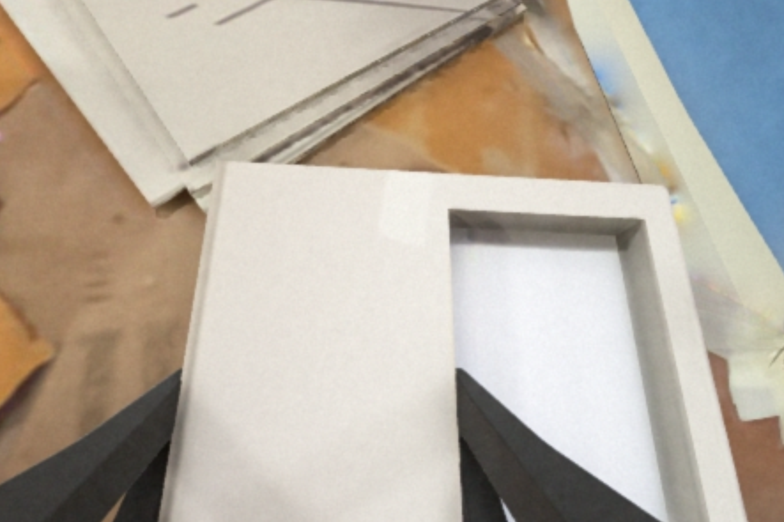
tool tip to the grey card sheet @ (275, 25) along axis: 10.1 centimetres
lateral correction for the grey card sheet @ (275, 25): left
